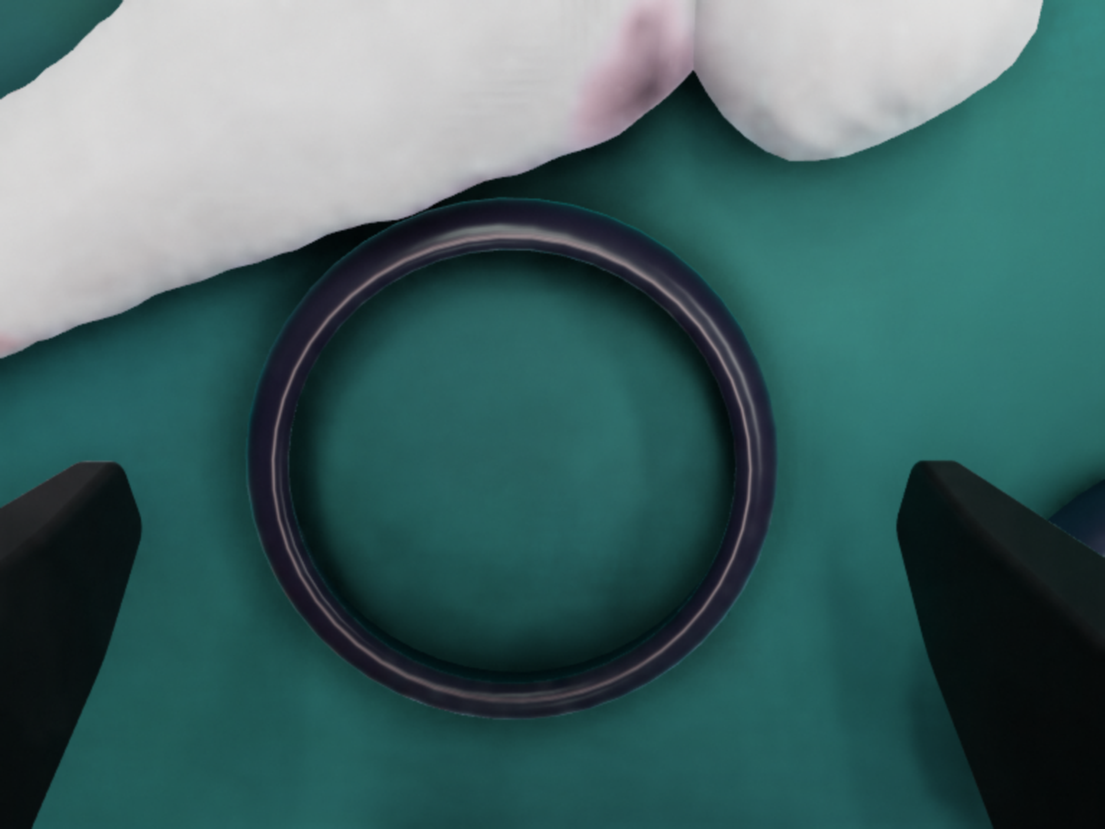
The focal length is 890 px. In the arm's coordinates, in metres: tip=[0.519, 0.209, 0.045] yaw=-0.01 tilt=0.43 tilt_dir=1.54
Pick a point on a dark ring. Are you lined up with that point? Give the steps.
Dark ring: at (551, 228)
Where the gripper would land: (527, 425)
Error right in the image ~ 0.005 m
Error up in the image ~ 0.031 m
Image right, in the arm's axes = (cos(yaw), sin(yaw)) = (cos(-0.01), sin(-0.01)) = (1.000, -0.010)
Image up, in the arm's axes = (-sin(yaw), cos(yaw)) = (0.010, 1.000)
Move = error right * image right + error up * image up = 0.005 * (1.000, -0.010) + 0.031 * (0.010, 1.000) = (0.005, 0.031) m
Goal = tip + move = (0.519, 0.209) + (0.005, 0.031) = (0.524, 0.240) m
Length of the move = sqrt(0.005**2 + 0.031**2) = 0.031 m
Lined up (within 0.02 m)? 0.031 >= 0.02, so no
